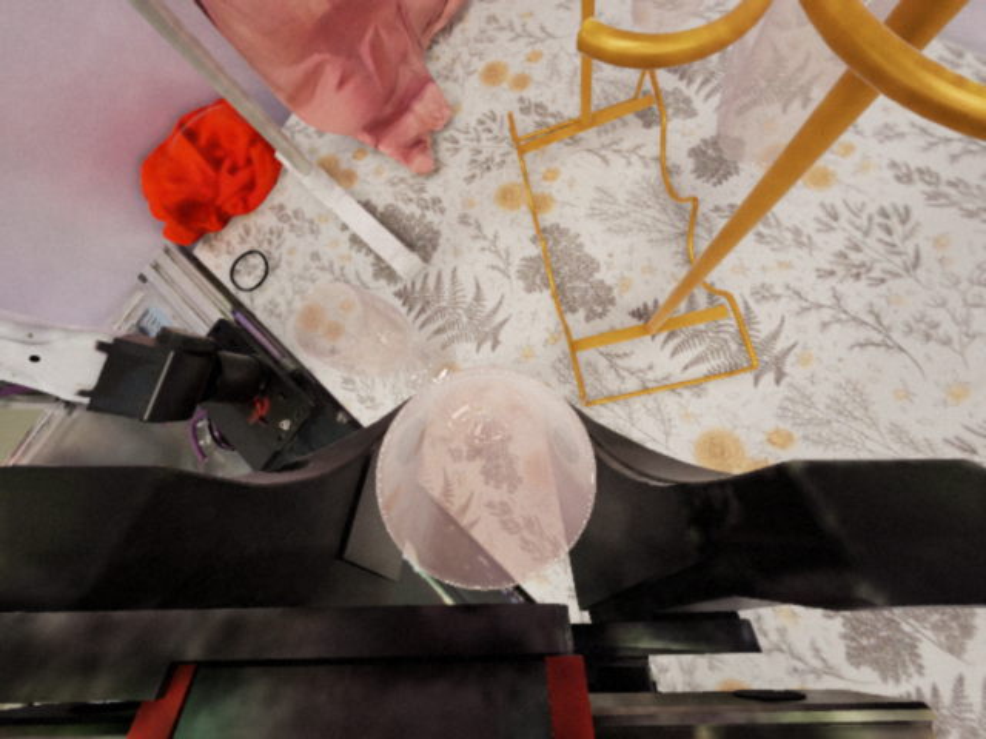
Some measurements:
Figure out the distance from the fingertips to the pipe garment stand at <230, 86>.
around 41 centimetres
